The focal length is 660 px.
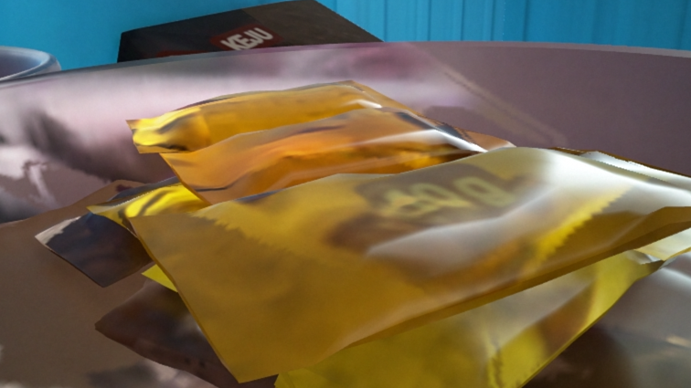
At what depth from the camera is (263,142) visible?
13.5cm

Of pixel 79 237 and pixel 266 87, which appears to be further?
pixel 266 87

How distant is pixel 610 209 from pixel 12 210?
16.0 cm

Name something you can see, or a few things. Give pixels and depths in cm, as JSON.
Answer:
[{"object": "snack packet", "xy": [517, 225], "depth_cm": 9.6}]

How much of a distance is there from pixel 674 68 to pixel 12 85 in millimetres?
195

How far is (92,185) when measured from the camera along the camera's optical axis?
8.27 inches

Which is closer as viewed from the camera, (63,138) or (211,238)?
(211,238)

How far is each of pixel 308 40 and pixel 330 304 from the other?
0.644m

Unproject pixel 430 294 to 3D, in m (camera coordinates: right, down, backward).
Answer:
(0.010, 0.012, -0.082)

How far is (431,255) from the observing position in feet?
0.284

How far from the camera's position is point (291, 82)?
24.4cm

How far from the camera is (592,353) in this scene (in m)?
0.116

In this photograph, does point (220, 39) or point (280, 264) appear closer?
point (280, 264)

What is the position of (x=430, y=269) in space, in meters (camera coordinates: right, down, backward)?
(0.011, 0.010, -0.085)

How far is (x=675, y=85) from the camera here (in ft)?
0.639

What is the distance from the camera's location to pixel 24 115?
0.632ft

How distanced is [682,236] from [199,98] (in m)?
0.164

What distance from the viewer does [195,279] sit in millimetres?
86
